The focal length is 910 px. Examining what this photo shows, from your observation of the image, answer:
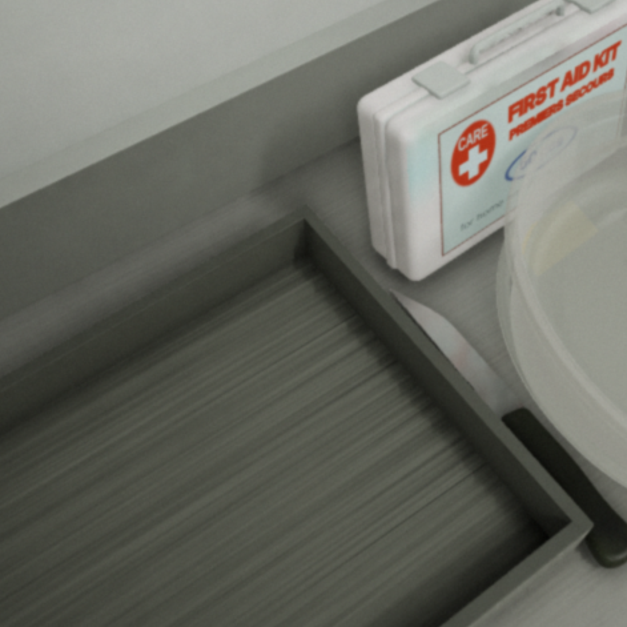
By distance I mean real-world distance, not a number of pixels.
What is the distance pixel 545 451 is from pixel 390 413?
8.6cm

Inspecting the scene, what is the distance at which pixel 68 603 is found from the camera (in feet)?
1.50

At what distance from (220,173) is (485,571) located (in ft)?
0.93

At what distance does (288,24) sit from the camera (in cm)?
54.2

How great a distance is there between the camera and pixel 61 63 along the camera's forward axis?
47.1cm

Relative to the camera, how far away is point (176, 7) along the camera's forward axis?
48.6 centimetres

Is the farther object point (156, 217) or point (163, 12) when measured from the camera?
point (156, 217)

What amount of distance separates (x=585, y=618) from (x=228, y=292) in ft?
0.87

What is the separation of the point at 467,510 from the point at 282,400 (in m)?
0.12

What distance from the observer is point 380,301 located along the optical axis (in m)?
0.51

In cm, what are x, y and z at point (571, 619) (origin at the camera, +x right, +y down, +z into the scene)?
(12.9, 15.3, 45.2)

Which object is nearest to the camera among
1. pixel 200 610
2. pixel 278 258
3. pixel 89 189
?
pixel 200 610

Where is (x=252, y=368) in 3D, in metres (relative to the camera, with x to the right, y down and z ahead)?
(-0.035, 0.031, 0.525)

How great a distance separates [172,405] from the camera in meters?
0.51

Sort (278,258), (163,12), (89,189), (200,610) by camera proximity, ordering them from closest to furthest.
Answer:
1. (200,610)
2. (163,12)
3. (89,189)
4. (278,258)

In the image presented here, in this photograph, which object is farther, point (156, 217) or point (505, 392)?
point (156, 217)

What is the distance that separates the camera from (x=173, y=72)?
20.41 inches

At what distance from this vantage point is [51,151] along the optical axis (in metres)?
0.51

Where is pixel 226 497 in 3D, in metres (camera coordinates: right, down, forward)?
(-0.046, 0.097, 0.484)

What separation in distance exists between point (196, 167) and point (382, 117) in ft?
0.43

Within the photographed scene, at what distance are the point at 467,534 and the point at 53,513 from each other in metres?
0.22

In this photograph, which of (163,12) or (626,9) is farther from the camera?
(626,9)

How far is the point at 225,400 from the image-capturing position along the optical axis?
515 millimetres
